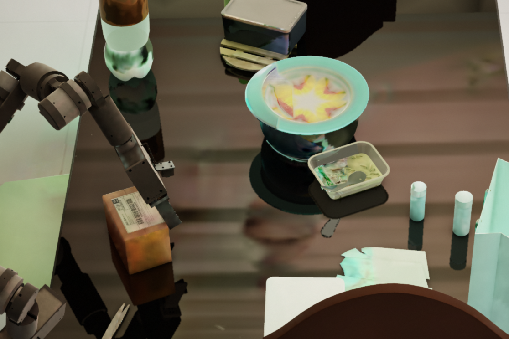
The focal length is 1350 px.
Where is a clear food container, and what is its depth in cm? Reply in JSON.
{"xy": [336, 155], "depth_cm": 272.8}
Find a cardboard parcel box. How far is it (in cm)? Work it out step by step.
Location: (135, 217)
Edges: (125, 189), (150, 268)
Span in the image = √((150 − 125)² + (268 − 189)²) = 83 px
True span ≈ 16.1 cm
Distance from the camera = focal length × true span / span in the image = 1350 × 16.1 / 83 = 261.9 cm
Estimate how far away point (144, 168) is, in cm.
239.9
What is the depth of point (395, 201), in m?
2.663
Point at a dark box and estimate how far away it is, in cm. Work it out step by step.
Location: (243, 37)
Edges: (224, 38), (305, 31)
Span in the image = √((305 − 224)² + (38 − 31)²) = 81 px
True span ≈ 18.3 cm
Distance from the camera = focal length × true span / span in the image = 1350 × 18.3 / 81 = 305.0 cm
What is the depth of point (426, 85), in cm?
293.0
